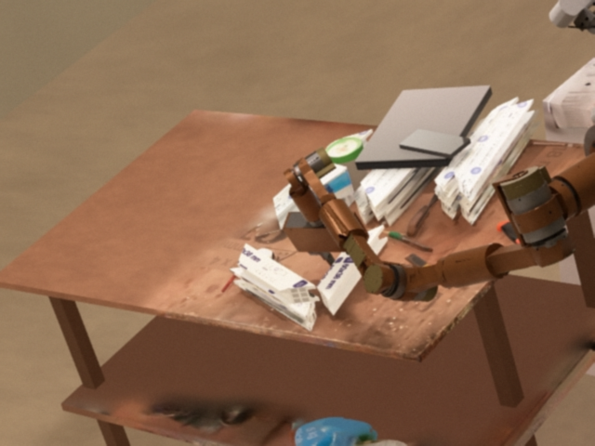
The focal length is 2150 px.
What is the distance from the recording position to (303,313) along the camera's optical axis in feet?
14.35

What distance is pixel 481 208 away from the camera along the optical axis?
4599 millimetres

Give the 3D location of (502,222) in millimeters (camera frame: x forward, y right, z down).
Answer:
(4511, 431, -1)

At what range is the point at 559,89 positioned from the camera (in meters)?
4.85

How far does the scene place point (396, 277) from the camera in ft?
13.37

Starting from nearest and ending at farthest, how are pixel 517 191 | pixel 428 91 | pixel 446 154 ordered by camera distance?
pixel 517 191
pixel 446 154
pixel 428 91

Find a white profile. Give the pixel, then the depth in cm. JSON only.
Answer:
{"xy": [334, 298], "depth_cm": 441.3}

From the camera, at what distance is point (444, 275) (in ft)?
13.04

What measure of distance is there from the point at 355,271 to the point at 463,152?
0.41 metres

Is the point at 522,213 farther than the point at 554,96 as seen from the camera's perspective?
No

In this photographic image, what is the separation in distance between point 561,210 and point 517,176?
10.1 cm

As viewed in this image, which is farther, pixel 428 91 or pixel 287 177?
pixel 428 91

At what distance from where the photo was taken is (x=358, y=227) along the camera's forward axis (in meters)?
4.14

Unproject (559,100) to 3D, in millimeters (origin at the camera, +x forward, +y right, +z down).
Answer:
(4800, 585, -273)

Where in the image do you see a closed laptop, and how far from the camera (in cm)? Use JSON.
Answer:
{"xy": [418, 108], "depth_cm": 488.3}

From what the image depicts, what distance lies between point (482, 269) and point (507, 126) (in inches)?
35.57

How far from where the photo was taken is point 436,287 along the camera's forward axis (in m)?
4.13

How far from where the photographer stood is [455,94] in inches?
192.64

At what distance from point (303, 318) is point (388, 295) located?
0.37m
